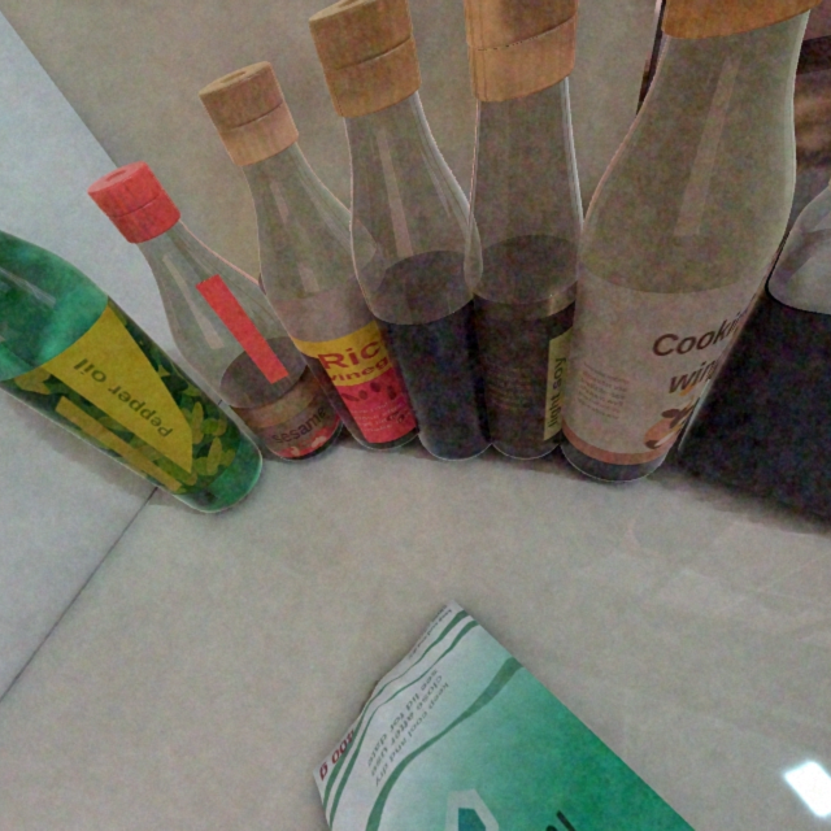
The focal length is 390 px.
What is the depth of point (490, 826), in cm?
14.0
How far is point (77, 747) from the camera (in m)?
0.244
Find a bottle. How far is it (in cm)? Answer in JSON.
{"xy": [683, 233], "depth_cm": 12.5}
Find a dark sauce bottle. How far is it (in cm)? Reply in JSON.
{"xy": [427, 207], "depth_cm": 15.4}
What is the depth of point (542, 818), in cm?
13.4
